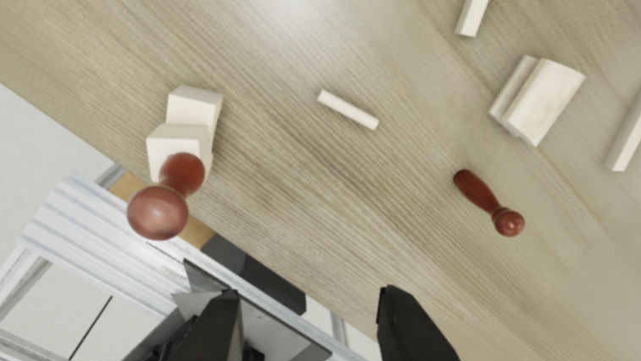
**Are the camera and the dark red wooden pin seen at <486, 197> separated by more than 50cm? Reply YES or NO.**
NO

**The wooden block seen at <522, 117> to the wooden round dowel seen at <324, 94>, how far in cm?**
13.5cm

**Next: the dark red wooden peg seen at <181, 170> or the wooden round dowel seen at <324, 94>, which is closer to the camera?**
the dark red wooden peg

**distance camera the cube seen at <176, 142>
(in cm)**
19.3cm

**What distance separates the dark red wooden peg seen at <181, 170> from the cube seen at <176, 142> in cm?**
2.2cm

**Check the photo: how much farther is the spot at <403, 256> than the spot at <463, 56> in cm?**
7.9cm

**Calculate the distance from the dark red wooden pin seen at <486, 197> to the spot at <447, 53>. (in cm)**
10.5cm

